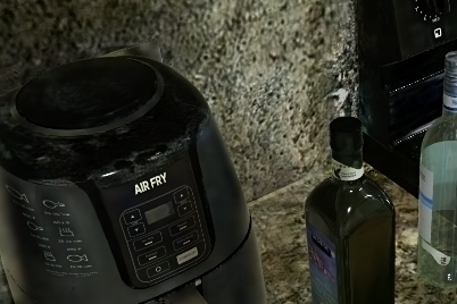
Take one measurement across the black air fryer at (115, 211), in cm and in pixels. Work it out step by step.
Real size ≈ 25.8 cm
Edges: (62, 64), (147, 299)
Size in the image = √((147 − 62)² + (299 − 64)²) = 250 px
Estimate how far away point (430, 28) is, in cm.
103.9
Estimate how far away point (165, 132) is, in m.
0.710
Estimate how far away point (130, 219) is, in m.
0.697
